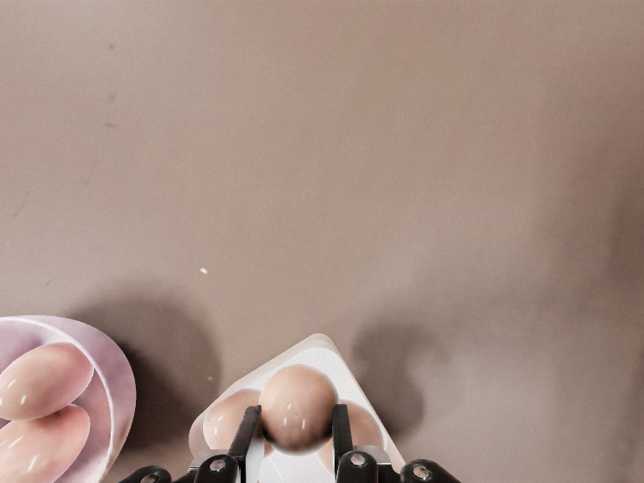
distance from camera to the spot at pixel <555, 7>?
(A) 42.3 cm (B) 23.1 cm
B
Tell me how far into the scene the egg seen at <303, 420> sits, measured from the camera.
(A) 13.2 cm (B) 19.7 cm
A
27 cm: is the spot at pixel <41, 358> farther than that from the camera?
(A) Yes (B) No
B
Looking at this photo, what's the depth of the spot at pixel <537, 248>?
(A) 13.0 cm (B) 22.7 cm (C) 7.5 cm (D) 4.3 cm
B
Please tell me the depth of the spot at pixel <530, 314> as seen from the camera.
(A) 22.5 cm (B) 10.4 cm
A
